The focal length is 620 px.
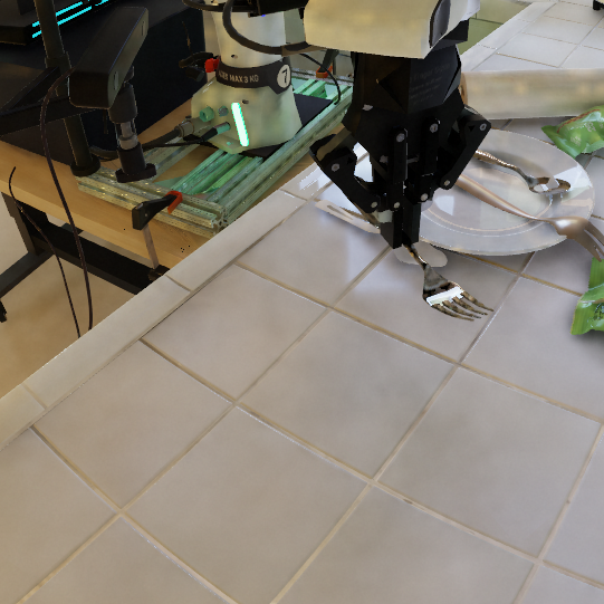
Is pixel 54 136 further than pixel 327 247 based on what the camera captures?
Yes

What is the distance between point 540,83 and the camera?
2.096 feet

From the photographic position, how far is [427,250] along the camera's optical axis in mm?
522

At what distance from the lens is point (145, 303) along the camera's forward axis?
20.18 inches

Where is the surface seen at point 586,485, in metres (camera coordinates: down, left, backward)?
(0.121, -0.170, -0.351)

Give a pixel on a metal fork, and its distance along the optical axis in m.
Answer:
(440, 297), 0.426 m

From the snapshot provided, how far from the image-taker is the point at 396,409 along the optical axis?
1.363ft

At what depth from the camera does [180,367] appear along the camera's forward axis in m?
0.461

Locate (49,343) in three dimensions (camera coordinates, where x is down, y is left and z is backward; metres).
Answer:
(0.149, 0.749, -1.770)

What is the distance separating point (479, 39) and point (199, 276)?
91.0 centimetres

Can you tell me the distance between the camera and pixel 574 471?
1.180ft

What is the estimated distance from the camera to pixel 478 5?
1.034ft

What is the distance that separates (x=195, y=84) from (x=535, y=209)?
0.920 meters

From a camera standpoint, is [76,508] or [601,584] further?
[76,508]

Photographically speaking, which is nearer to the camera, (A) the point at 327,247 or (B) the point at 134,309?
(B) the point at 134,309

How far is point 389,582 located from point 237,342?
0.709ft

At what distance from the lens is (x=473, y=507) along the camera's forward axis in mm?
355

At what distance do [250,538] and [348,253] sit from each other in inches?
10.53
